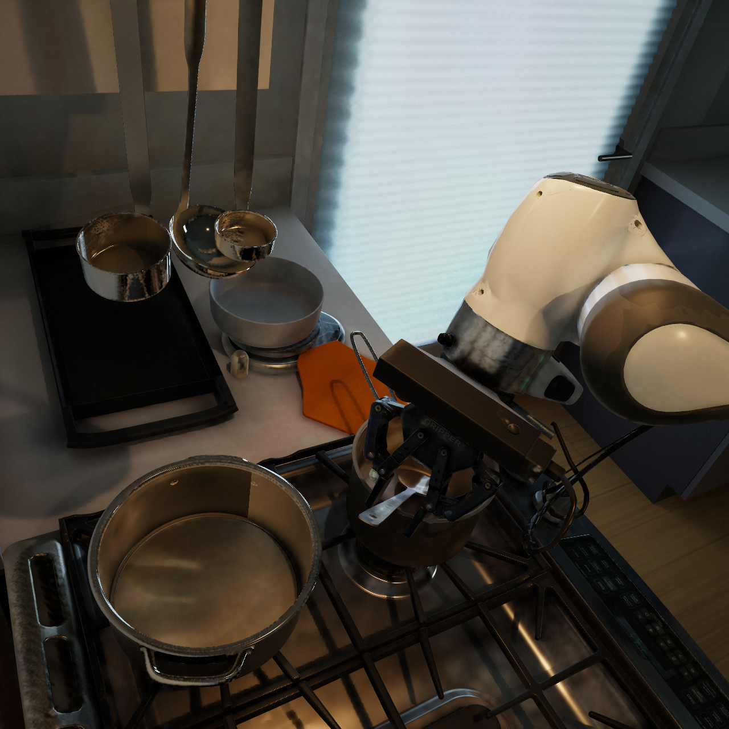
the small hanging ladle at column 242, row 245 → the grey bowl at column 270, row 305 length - 517 mm.
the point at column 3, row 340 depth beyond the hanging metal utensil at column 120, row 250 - 437 mm.
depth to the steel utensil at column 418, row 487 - 867 mm.
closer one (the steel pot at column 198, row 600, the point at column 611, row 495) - The steel pot at column 198, row 600.
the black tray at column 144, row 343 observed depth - 1040 mm.
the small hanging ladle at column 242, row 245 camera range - 589 mm.
